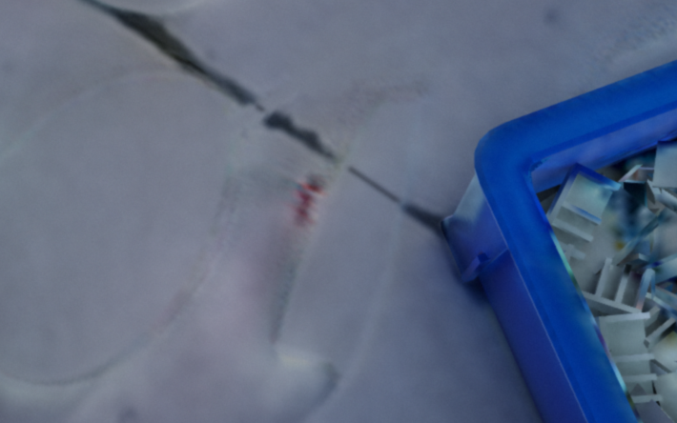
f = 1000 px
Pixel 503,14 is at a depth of 299 millimetres.
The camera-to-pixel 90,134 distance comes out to 283 millimetres.
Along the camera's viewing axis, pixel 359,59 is 293 millimetres out.
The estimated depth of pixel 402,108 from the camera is 290 millimetres.
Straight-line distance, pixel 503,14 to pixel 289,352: 119 millimetres.
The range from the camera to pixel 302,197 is 281 millimetres.
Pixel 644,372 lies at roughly 234 millimetres from the camera.
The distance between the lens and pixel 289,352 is 269 millimetres.
